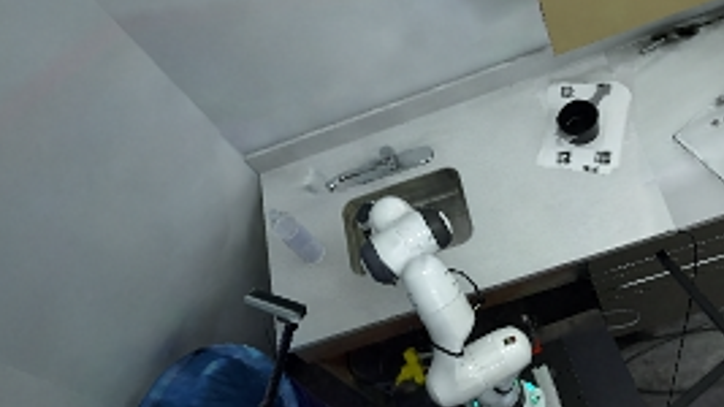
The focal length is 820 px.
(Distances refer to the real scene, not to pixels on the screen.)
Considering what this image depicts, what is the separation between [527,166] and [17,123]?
134.0 cm

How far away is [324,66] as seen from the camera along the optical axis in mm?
2325

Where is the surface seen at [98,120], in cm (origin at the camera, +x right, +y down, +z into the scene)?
(-67.0, -21.2, 215.1)

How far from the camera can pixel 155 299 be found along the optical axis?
2564 millimetres

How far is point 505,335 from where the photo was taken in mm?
1829

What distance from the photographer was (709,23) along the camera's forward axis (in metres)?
2.311

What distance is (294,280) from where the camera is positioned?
246.8 cm

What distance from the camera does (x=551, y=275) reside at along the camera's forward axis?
2284mm

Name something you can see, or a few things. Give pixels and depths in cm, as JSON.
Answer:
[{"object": "black pot", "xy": [578, 131], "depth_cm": 233.9}]

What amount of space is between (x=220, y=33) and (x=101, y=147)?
0.431m

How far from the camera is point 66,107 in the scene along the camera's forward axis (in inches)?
81.20

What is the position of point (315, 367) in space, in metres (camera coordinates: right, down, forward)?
(-0.179, 0.652, 3.284)

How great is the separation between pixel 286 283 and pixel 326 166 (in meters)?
0.399

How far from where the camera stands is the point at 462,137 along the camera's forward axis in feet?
8.143
